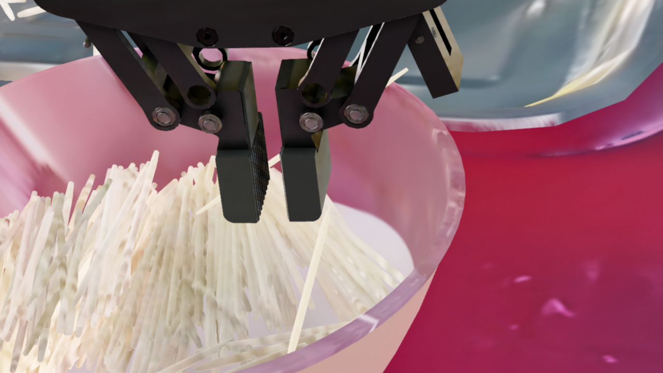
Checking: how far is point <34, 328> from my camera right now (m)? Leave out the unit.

0.575

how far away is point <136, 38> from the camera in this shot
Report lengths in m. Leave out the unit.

0.535

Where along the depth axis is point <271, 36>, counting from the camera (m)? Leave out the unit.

0.508

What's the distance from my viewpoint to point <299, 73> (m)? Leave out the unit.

0.527

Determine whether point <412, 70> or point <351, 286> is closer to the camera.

point <351, 286>

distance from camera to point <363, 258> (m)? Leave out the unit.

0.591

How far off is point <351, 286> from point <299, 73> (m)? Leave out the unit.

0.074

